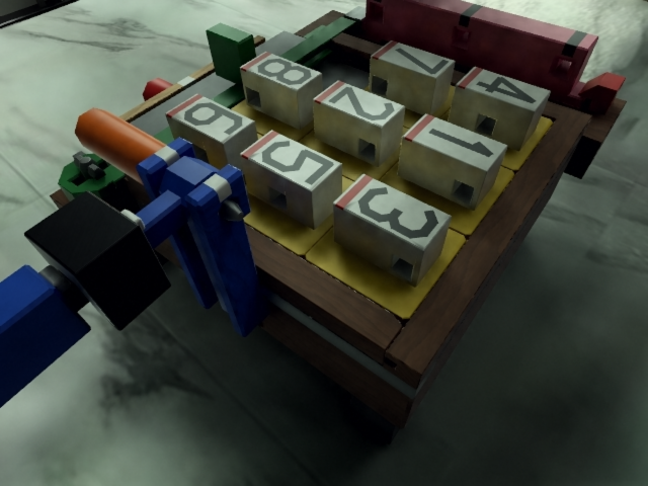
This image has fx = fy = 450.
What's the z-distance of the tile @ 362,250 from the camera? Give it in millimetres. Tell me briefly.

Somewhere near 170mm.

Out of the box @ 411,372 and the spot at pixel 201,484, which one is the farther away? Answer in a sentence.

I think the spot at pixel 201,484.

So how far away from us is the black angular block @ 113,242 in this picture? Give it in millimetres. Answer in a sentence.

It's about 113mm away.

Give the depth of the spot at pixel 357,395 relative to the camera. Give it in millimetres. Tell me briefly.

Around 195mm.

